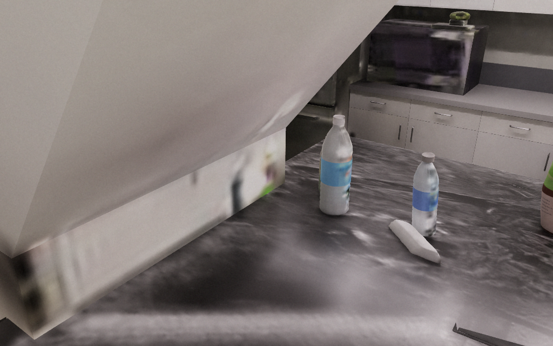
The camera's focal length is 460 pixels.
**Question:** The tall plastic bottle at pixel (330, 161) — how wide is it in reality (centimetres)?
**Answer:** 8.0 centimeters

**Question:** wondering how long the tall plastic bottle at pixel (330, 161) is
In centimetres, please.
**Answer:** 27.1 centimeters

